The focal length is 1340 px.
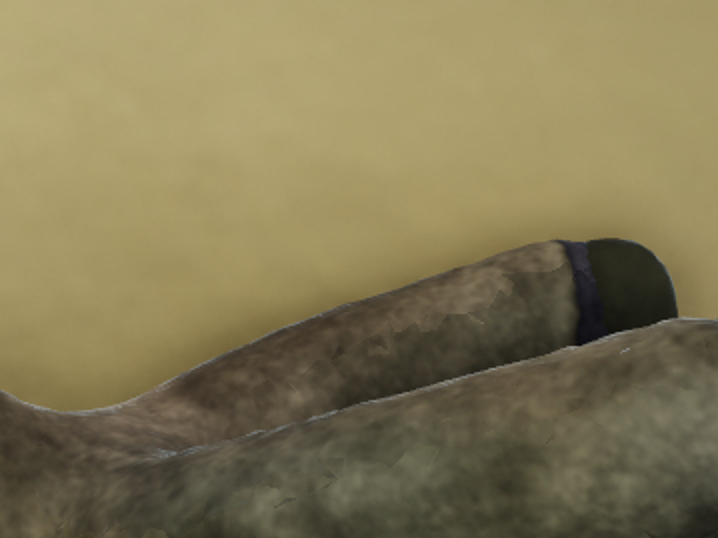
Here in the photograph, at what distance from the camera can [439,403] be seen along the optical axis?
0.16m

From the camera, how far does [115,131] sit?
204 mm

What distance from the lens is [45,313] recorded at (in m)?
0.21

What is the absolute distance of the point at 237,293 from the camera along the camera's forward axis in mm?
213

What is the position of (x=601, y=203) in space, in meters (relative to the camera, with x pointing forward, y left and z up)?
(0.220, -0.037, 0.011)

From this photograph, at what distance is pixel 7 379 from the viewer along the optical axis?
209 millimetres

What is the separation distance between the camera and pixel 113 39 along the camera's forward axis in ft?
0.66

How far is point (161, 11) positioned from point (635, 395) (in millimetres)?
91

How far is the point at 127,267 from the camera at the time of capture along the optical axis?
8.22 inches

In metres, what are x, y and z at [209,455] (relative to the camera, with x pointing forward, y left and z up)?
(0.170, 0.019, -0.023)

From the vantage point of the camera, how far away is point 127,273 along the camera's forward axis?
0.686ft

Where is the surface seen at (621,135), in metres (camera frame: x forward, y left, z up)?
(0.218, -0.040, 0.021)

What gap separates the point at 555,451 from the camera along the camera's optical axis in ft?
0.52

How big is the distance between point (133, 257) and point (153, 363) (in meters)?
0.02
